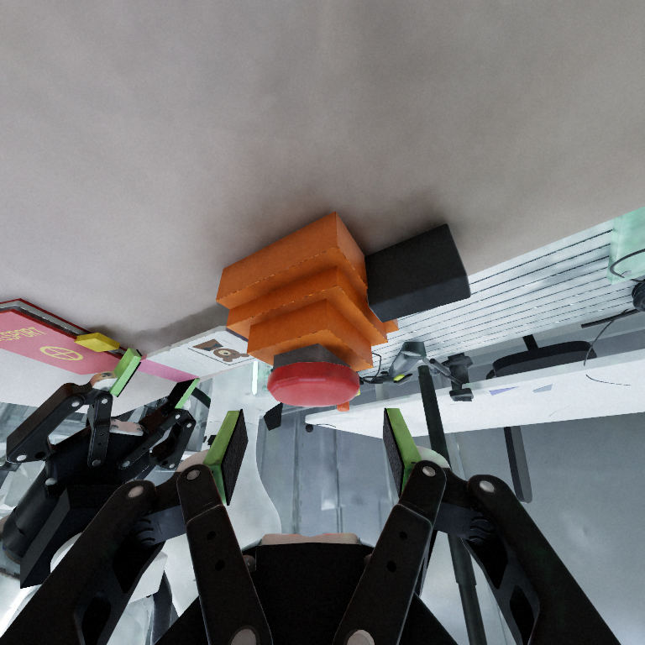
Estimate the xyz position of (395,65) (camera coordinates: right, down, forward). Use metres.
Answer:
(0.027, -0.095, 0.100)

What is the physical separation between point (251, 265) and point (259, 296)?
2.0 centimetres

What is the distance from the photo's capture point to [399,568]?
7.0 centimetres

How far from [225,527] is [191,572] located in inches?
21.55

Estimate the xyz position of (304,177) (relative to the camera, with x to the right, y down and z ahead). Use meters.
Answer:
(-0.009, -0.073, 0.136)

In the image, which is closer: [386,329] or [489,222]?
[489,222]

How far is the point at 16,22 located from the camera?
89 mm

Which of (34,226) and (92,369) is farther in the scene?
(92,369)

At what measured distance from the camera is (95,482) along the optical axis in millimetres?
248

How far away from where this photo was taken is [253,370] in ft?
2.002

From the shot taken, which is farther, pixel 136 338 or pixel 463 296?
pixel 136 338

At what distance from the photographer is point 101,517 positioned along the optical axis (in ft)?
0.288

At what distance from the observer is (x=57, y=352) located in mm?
276

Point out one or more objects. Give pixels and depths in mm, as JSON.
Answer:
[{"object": "orange stepped block", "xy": [352, 309], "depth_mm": 162}]

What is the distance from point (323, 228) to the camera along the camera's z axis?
0.493ft

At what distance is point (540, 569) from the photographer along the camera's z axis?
0.237ft

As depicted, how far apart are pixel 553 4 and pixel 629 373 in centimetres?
75.8

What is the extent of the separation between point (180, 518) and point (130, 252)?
160 mm
